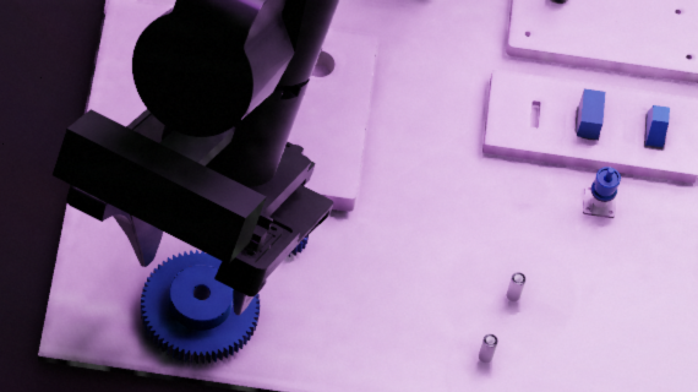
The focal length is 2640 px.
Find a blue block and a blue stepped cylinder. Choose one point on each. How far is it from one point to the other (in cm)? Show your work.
Blue block: pixel (592, 118), depth ≈ 142.3 cm
Blue stepped cylinder: pixel (603, 188), depth ≈ 140.4 cm
Offset across the image ≈ 3.9 cm
Depth offset = 142.3 − 140.4 = 1.9 cm
Distance = √(offset across the image² + depth offset²) = √(3.9² + 1.9²) = 4.3 cm
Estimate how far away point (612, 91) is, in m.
1.451
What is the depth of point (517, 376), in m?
1.379
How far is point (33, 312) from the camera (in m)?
1.388
